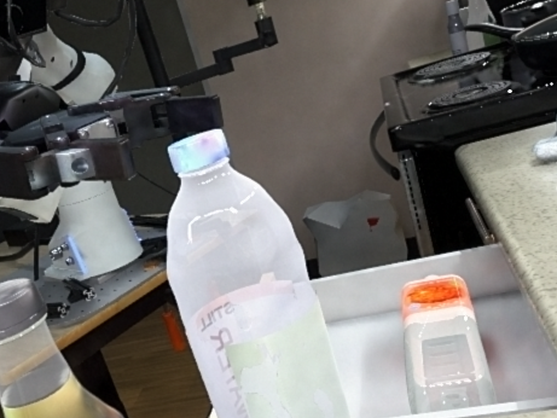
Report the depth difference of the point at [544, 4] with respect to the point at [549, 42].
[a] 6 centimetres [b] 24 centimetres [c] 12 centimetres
[b]
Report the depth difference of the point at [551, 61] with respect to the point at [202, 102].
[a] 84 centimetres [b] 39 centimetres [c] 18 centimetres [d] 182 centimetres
[a]
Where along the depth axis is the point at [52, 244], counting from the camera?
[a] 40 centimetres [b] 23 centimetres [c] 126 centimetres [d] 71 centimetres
[c]
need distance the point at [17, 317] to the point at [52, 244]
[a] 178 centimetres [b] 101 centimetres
[b]
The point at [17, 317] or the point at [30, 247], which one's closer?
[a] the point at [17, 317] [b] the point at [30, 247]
[a]
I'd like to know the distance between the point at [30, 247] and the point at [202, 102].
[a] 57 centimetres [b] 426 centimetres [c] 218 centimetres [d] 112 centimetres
[d]
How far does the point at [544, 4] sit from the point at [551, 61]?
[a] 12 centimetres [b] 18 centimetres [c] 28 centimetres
[c]
